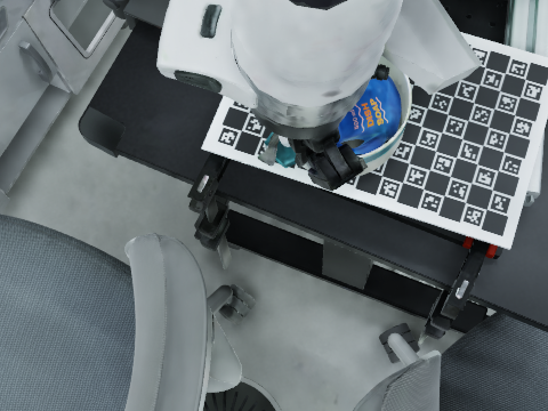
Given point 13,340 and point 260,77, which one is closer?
point 260,77

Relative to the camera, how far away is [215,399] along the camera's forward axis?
150.8cm

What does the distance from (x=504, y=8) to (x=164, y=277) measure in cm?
46.4

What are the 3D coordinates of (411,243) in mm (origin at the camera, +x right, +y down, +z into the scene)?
(135, 37, 781)

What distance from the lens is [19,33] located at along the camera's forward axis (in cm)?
137.8

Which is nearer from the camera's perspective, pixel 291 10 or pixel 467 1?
pixel 291 10

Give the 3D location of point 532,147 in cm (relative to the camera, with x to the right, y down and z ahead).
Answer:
(24.3, -5.4, 74.5)

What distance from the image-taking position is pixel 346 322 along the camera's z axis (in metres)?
1.540

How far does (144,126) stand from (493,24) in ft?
1.263

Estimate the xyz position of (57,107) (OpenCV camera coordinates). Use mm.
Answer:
(-433, -196, 1627)

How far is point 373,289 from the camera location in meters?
1.454

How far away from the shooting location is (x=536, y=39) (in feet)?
2.587

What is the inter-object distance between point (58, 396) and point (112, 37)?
85.3 cm

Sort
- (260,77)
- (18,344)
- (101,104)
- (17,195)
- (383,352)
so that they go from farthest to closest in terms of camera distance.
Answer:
1. (17,195)
2. (383,352)
3. (18,344)
4. (101,104)
5. (260,77)

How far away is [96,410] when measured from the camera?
3.472 feet

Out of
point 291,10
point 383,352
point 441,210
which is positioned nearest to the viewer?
point 291,10

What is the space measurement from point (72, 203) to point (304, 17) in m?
1.378

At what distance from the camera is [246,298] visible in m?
1.510

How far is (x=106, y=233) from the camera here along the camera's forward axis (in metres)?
1.628

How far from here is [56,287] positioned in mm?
1108

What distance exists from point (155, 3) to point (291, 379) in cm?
86.3

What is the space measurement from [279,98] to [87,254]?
2.417ft

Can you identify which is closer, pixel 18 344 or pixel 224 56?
pixel 224 56
